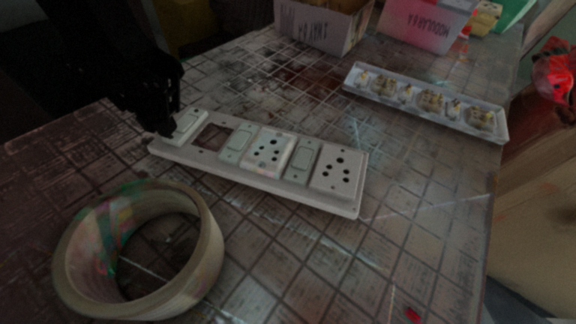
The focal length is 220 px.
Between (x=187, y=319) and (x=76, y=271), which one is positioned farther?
(x=187, y=319)

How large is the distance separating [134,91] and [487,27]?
0.692 m

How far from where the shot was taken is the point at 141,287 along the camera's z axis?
0.171 m

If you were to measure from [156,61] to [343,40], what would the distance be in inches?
12.45

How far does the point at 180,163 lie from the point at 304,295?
0.180 meters

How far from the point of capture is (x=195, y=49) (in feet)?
3.605

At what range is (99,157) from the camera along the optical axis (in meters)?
0.236

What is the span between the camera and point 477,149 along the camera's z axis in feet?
0.963

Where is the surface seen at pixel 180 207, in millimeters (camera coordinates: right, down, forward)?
(-98, 41, 199)

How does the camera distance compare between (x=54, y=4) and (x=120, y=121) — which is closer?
(x=54, y=4)

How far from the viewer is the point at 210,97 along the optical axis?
0.309m

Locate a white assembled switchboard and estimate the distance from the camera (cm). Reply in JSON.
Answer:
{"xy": [487, 122], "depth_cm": 30.1}

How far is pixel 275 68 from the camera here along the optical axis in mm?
367

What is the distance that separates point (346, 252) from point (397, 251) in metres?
0.048

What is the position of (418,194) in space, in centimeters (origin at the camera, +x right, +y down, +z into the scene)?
(14.5, 3.6, 24.3)

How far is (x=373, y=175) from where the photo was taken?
0.253m

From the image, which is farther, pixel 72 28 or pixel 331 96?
pixel 331 96

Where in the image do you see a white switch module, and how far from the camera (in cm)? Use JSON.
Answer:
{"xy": [237, 144], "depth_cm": 22.9}

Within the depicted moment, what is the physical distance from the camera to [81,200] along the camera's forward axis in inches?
8.14
